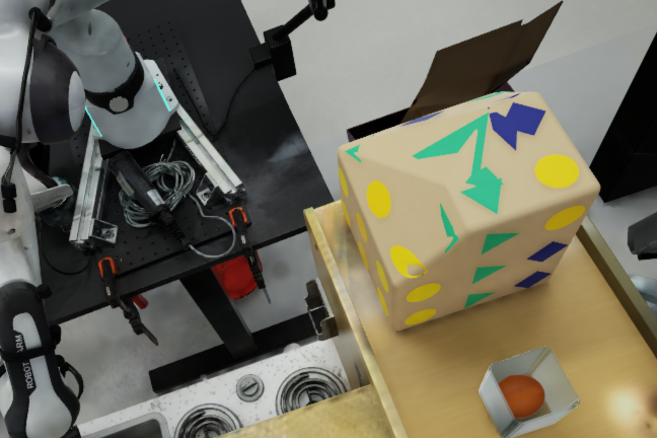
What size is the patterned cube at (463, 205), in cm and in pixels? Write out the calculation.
Real span ≈ 22.5 cm
Endpoints: (356, 242), (586, 165)
Span in the image = √((586 - 356)² + (242 - 165)²) = 243 px
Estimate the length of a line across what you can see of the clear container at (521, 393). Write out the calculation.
Real span ≈ 8.7 cm
Endpoints: (487, 411), (564, 372)
Span in the image = √((564 - 487)² + (411 - 372)²) = 86 px
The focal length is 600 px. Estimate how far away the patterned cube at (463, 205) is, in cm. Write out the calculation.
Distance = focal length · real span / span in the image = 600 · 22.5 / 243 = 55.6 cm
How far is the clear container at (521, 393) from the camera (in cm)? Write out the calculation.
Distance = focal length · real span / span in the image = 600 · 8.7 / 86 = 60.7 cm
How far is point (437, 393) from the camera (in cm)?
62.8
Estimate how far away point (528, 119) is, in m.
0.531
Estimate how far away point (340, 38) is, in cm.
220.6
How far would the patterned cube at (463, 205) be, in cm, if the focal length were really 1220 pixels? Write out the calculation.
Distance = focal length · real span / span in the image = 1220 · 22.5 / 243 = 113.0 cm
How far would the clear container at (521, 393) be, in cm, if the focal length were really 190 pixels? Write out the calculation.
Distance = focal length · real span / span in the image = 190 · 8.7 / 86 = 19.2 cm
